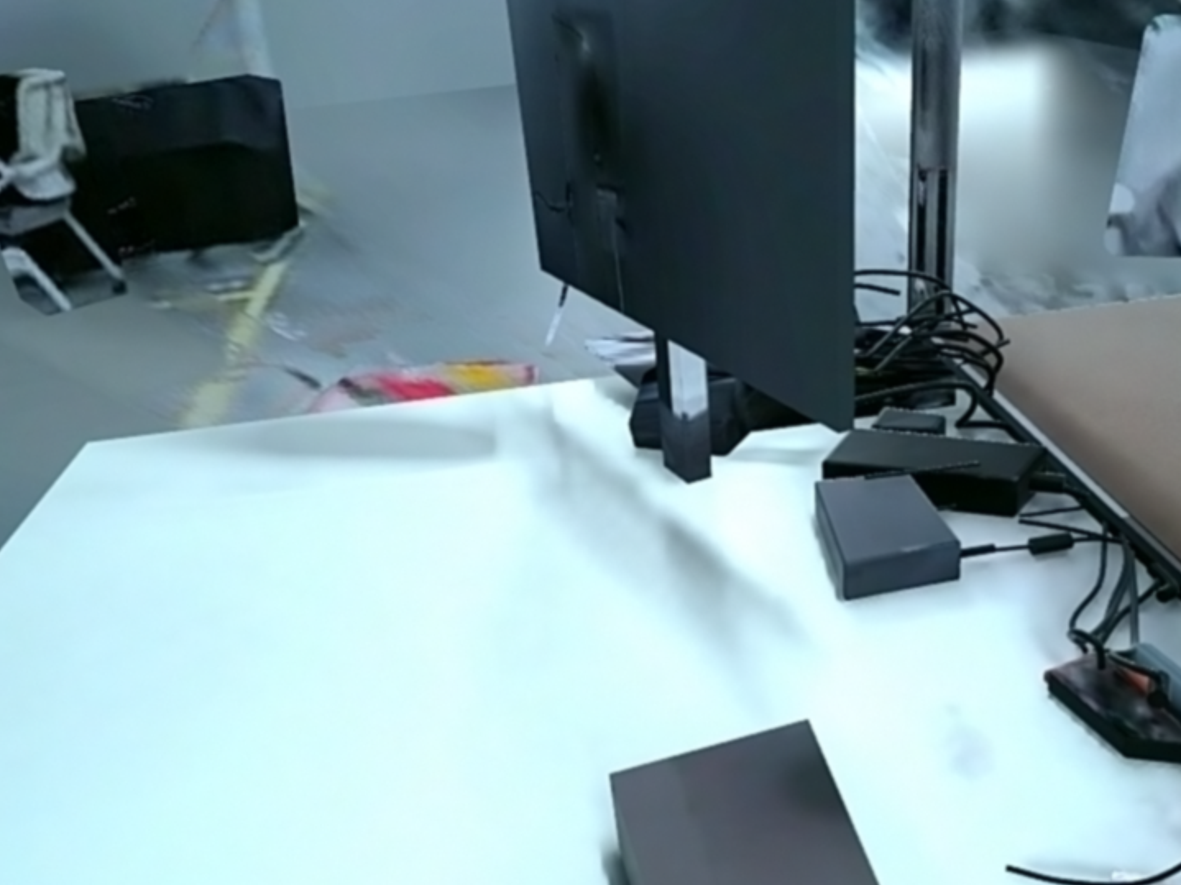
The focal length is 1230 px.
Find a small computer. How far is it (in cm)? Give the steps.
Position in the image: (864, 526)
Edge pixels: (824, 542), (944, 520)
Apparent size = √((944 − 824)² + (542 − 520)²) = 122 px
Physical size ≈ 9.2 cm
Depth = focal length × physical size / apparent size = 1230 × 9.2 / 122 = 92.8 cm
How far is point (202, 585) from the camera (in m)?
1.025
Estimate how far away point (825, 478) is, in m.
1.051
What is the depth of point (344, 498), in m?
1.159
